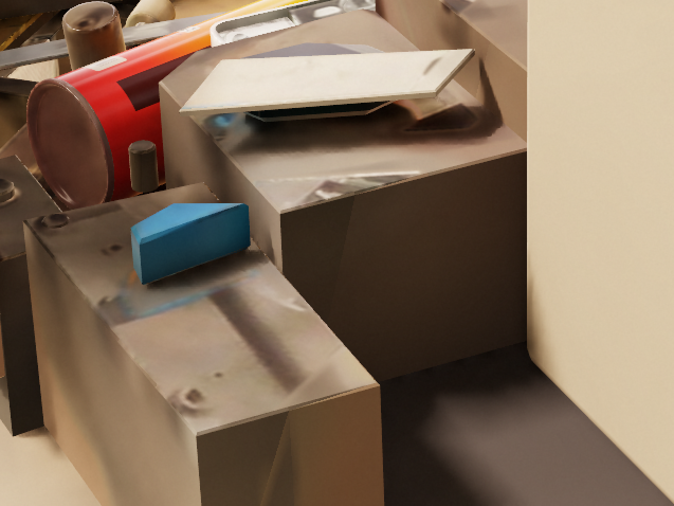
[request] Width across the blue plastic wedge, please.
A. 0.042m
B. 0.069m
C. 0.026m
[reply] C
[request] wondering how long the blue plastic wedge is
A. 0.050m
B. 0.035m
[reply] A
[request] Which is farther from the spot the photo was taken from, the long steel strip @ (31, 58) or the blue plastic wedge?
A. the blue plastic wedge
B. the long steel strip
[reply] B
